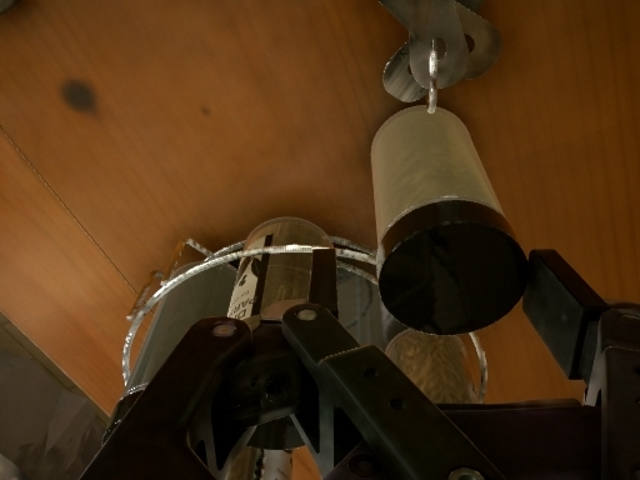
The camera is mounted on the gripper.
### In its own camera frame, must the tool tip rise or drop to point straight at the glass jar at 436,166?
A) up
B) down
A

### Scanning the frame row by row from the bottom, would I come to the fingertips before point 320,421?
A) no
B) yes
A

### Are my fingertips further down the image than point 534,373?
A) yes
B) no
B

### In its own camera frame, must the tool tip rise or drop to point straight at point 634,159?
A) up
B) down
A

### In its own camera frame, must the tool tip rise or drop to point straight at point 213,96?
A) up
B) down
A

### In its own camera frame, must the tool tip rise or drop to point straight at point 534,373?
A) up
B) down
B

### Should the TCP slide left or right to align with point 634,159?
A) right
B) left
A

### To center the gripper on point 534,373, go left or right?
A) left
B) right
B

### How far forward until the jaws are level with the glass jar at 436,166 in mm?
18 mm

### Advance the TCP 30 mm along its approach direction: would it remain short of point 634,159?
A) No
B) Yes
B

